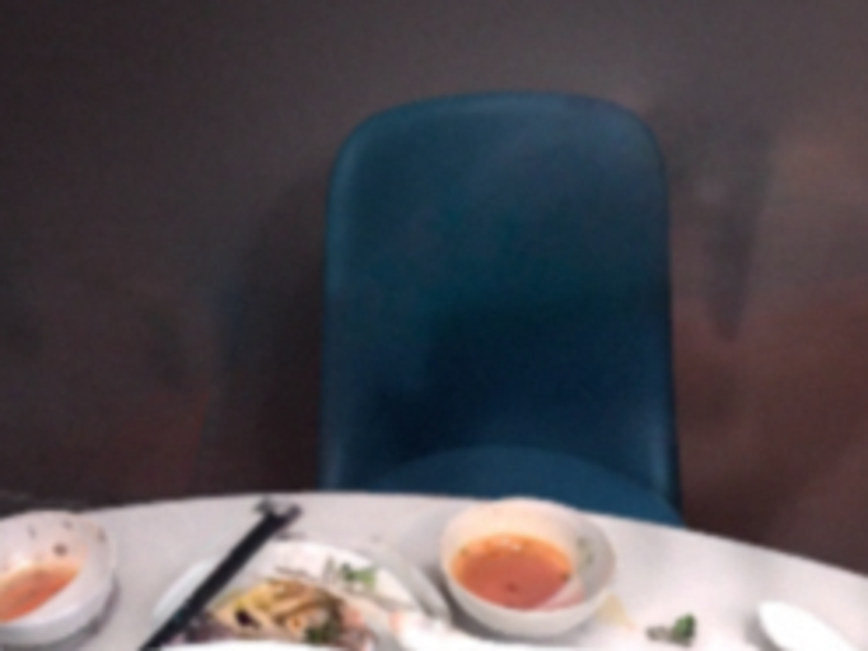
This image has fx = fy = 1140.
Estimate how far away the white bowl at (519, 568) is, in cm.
77.5
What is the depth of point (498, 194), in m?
1.423
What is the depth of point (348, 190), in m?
1.339
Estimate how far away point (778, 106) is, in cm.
136.2
